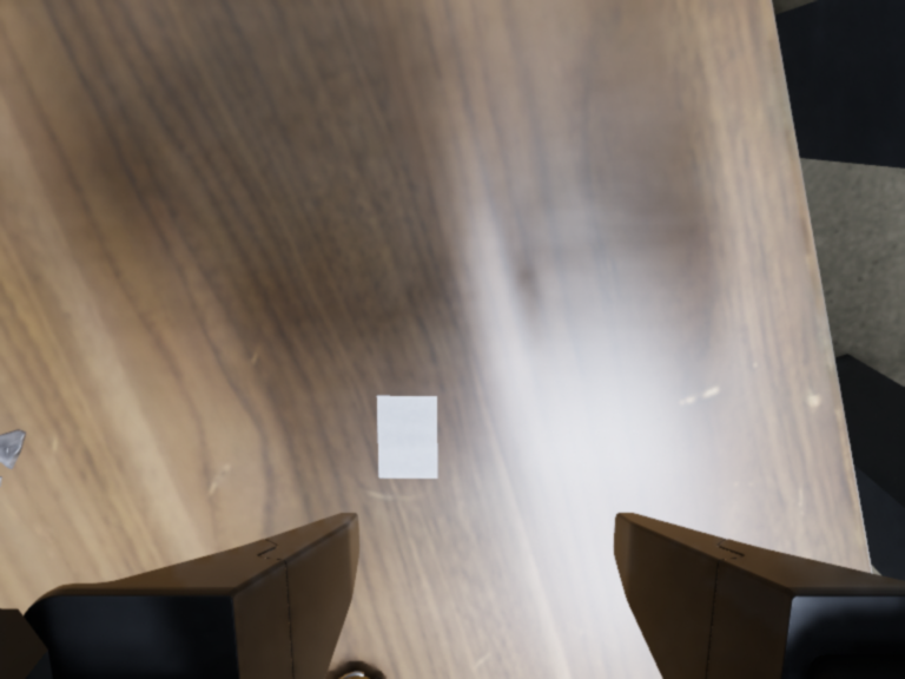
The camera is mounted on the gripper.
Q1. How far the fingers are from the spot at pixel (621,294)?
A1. 9.1 cm

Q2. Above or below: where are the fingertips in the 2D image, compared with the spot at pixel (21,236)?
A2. below

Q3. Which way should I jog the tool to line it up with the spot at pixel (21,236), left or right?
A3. left

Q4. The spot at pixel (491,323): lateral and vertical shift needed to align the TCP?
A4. right: 0.4 cm, up: 3.1 cm

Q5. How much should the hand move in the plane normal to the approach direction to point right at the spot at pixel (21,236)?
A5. left: 13.7 cm, up: 5.8 cm

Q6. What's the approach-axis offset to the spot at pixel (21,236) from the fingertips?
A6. 7.1 cm

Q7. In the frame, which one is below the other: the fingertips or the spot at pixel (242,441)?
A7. the fingertips

